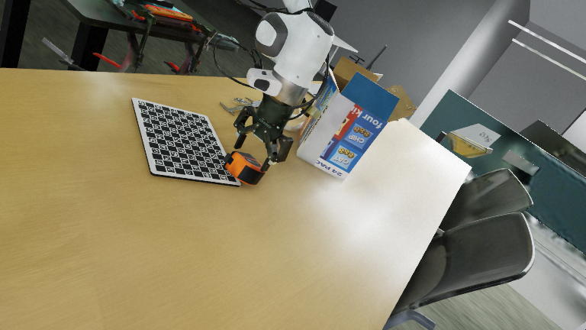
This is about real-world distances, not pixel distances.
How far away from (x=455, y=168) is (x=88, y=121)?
1.84 metres

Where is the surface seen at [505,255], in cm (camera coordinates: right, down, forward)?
(54.1, 23.0, 97.8)

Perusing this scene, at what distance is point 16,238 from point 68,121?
32.2 cm

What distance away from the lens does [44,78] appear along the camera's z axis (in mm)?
838

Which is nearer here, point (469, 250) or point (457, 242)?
point (469, 250)

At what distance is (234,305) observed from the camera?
0.59 meters

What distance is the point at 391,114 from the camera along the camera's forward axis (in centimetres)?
108.3

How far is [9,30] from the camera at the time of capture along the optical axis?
5.994ft

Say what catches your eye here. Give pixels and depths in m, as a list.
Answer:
- cardboard snack box (345, 108): 1.091 m
- tape measure (236, 160): 0.867 m

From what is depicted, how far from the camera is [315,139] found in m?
1.14

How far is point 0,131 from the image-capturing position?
2.120 feet

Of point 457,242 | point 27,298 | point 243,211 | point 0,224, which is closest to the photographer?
point 27,298

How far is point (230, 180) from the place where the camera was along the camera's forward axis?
862 millimetres

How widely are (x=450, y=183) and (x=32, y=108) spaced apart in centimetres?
162.4

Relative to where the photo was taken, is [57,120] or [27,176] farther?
[57,120]

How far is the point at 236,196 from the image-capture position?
837 millimetres

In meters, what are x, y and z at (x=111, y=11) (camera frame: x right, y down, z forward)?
(-0.533, -0.451, 1.126)

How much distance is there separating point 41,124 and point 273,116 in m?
0.44
